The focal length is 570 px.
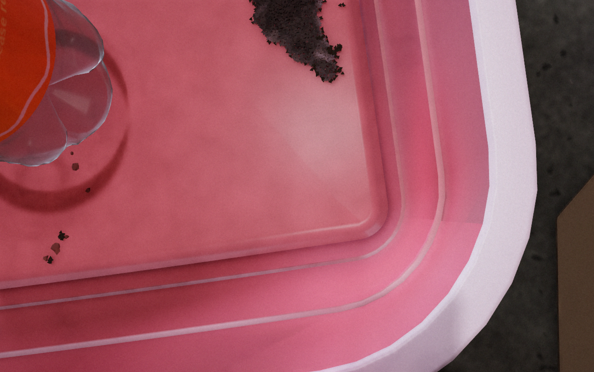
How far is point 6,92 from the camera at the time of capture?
10.03 inches

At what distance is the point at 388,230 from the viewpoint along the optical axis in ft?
1.037

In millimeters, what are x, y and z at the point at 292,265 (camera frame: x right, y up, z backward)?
(-2, -42, -298)

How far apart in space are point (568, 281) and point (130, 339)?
0.257m

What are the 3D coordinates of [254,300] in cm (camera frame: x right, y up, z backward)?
(-1.7, -4.7, -23.3)

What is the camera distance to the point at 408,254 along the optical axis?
21.7cm

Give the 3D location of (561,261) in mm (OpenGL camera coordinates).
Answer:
(157, -45, -337)

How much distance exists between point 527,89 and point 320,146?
22.1 centimetres

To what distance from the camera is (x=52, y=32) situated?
0.279 metres

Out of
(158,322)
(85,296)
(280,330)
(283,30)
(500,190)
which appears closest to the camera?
(500,190)

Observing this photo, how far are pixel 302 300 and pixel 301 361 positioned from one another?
6.7 centimetres

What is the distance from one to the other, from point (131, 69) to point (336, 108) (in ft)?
0.450

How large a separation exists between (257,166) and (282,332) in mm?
187

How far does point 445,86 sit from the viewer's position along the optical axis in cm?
17.8

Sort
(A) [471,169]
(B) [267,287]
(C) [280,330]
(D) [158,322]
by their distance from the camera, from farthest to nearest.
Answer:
(B) [267,287] → (D) [158,322] → (C) [280,330] → (A) [471,169]

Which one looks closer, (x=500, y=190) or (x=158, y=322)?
(x=500, y=190)

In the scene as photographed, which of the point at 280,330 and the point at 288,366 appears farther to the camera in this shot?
the point at 280,330

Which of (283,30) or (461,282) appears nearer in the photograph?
(461,282)

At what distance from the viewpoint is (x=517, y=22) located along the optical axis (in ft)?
0.458

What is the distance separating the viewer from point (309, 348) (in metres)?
0.161

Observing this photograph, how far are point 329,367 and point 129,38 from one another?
29.5cm

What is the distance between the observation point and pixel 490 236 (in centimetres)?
13.7

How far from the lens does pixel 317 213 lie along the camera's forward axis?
0.354 metres
